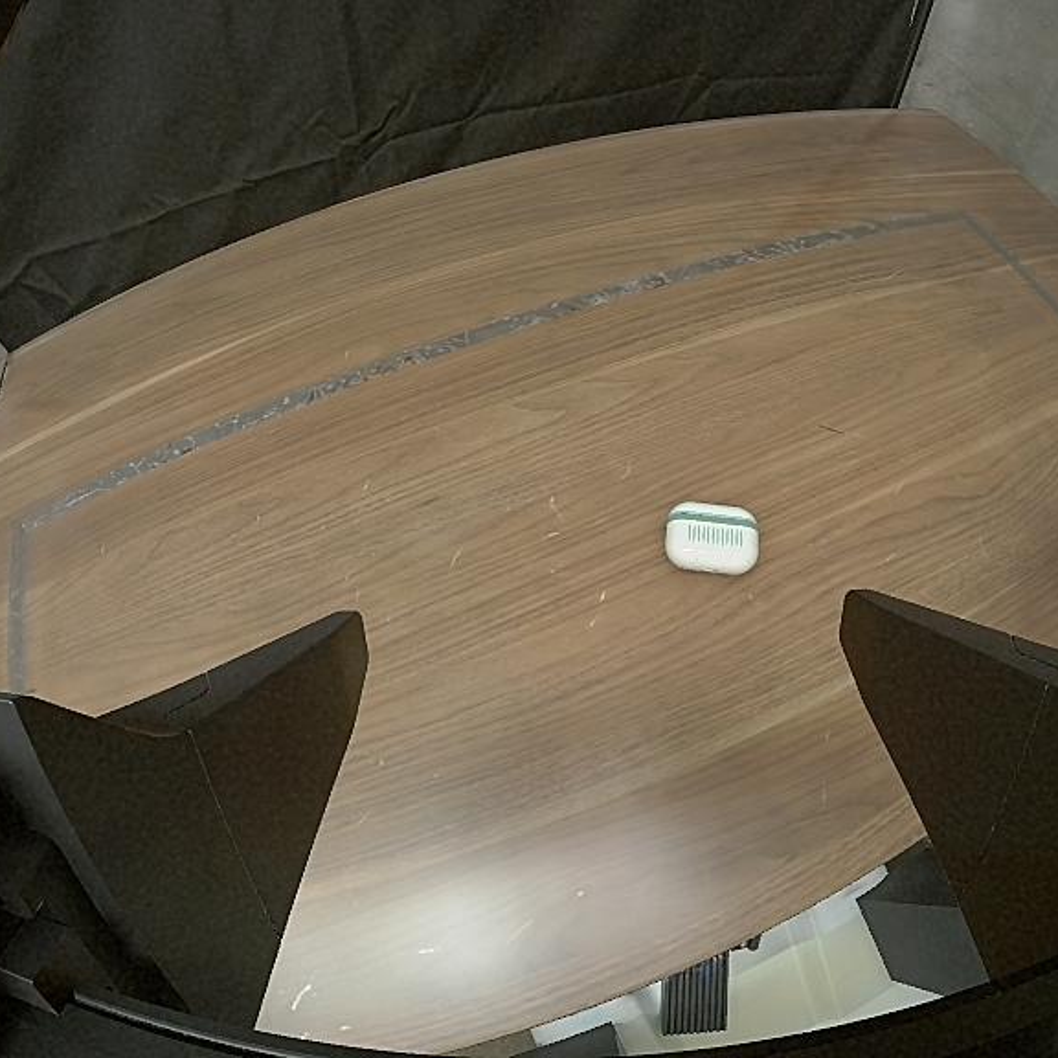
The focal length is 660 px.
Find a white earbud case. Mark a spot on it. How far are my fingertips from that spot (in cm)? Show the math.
Where the fingertips would meet: pixel (609, 633), depth ≈ 11.2 cm
White earbud case: pixel (708, 526), depth ≈ 39.7 cm
Ahead = object depth − fingertip depth = 39.7 − 11.2 = 28.5 cm
Right of the fingertips ≈ 9.4 cm
Down from the fingertips ≈ -2.0 cm
Straight-line distance = √(ahead² + right² + down²) = √(28.5² + 9.4² + (-2.0)²) = 30.1 cm
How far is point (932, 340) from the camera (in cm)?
49.7
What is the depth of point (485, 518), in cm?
43.3
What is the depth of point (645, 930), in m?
0.308
